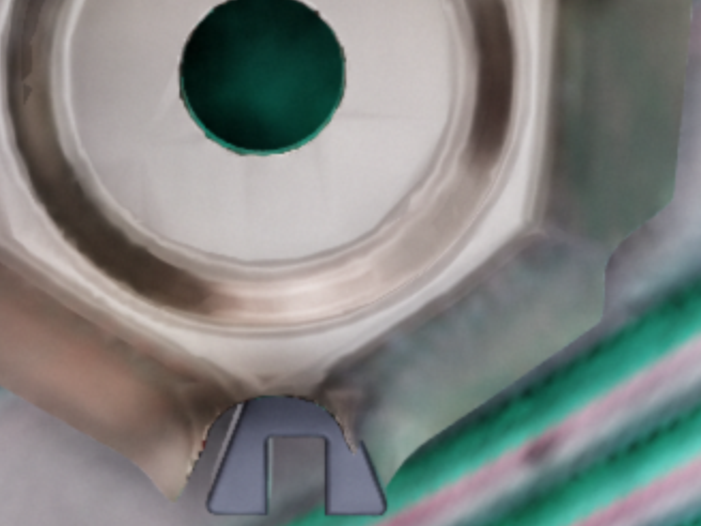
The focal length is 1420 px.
3D dist the grey slider at (244, 488) to the spot at (268, 231) (inches): 1.0
depth reading for the grey slider at (244, 488) (inches): 5.6
the spot at (289, 411) range from camera (inches): 5.5
the spot at (454, 157) z-depth (inches): 5.3
the spot at (268, 231) camera range (inches): 5.3
the spot at (400, 67) depth value (inches): 5.2
depth at the spot at (75, 127) (inches): 5.2
depth to the spot at (667, 193) (inches): 5.8
